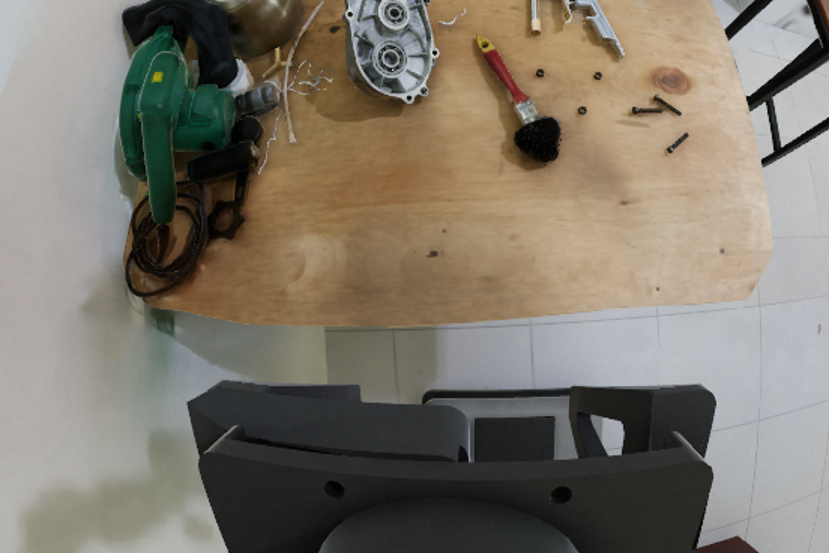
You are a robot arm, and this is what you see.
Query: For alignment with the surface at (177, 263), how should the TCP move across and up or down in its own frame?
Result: left: 353 millimeters, then up: 34 millimeters
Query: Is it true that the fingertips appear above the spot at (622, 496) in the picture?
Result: yes
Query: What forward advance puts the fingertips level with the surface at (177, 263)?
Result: about 243 millimeters
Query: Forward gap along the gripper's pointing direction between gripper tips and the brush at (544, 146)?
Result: about 279 millimeters
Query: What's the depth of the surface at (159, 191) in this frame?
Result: about 329 millimeters
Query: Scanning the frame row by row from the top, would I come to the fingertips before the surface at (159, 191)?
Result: no
